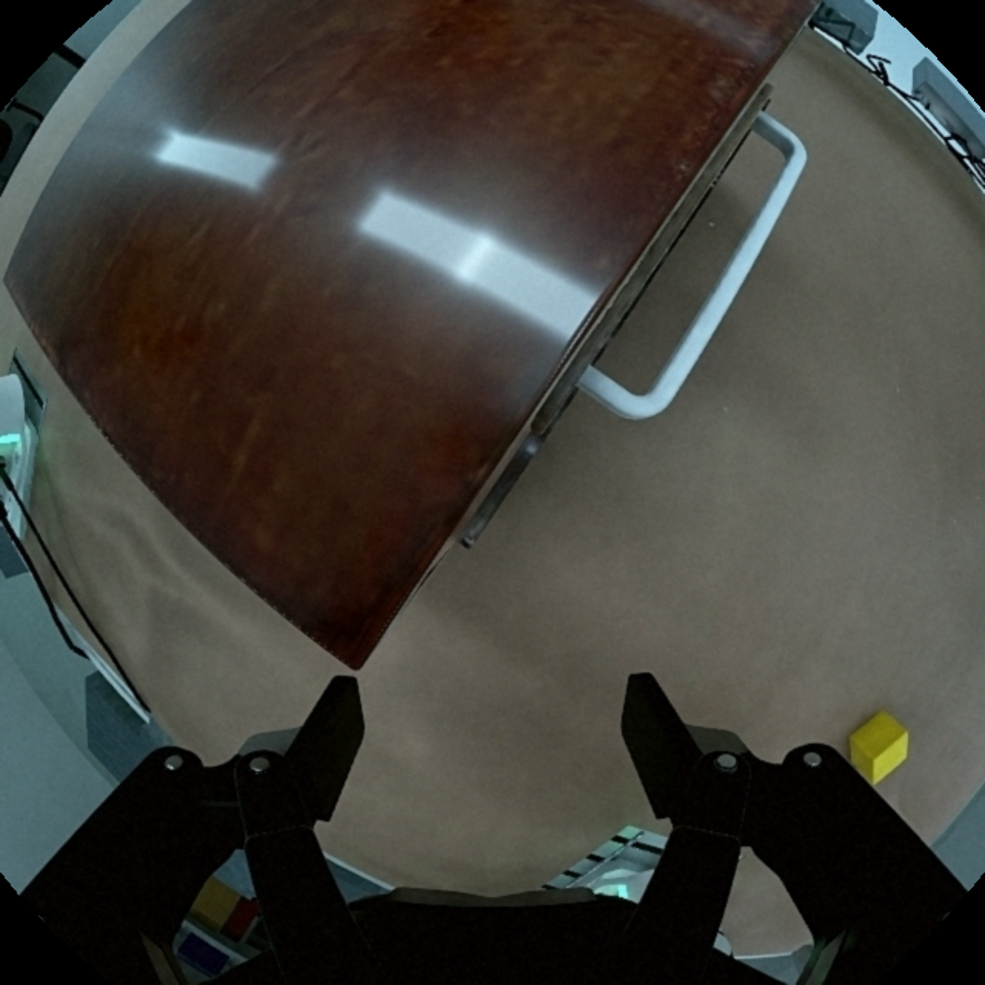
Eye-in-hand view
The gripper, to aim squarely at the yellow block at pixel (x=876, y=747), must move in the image down.
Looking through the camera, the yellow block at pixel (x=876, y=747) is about 24.7 cm away.
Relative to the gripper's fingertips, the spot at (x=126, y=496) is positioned 37.1 cm to the left, 2.7 cm up and 21.2 cm forward.
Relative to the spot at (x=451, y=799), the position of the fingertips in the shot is higher.
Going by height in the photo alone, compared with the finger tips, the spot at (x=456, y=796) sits lower.
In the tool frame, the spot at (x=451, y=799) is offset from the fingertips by 3.8 cm to the left, 25.2 cm down and 17.8 cm forward.
